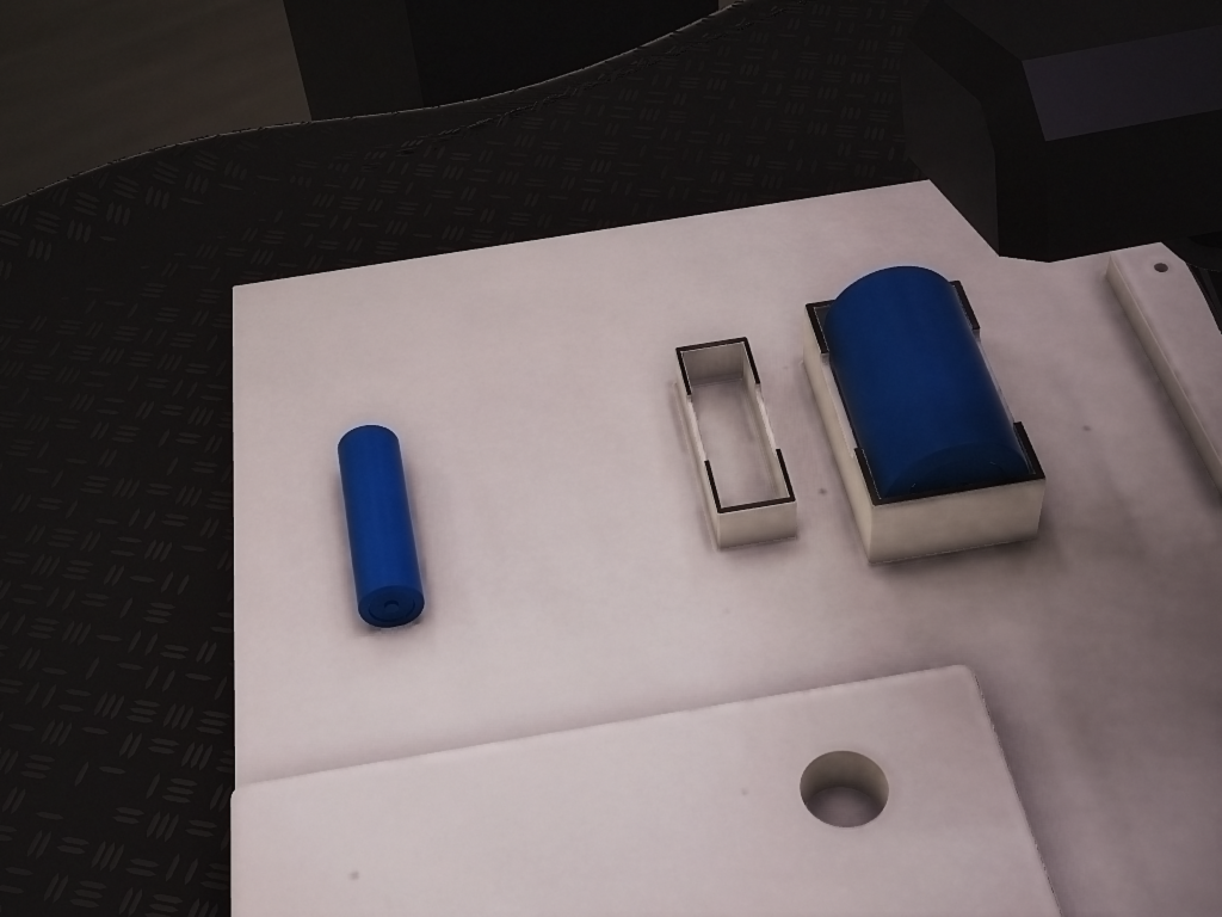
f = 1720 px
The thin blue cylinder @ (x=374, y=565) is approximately 0.014 m in width.
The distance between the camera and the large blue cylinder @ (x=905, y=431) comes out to 0.371 m.
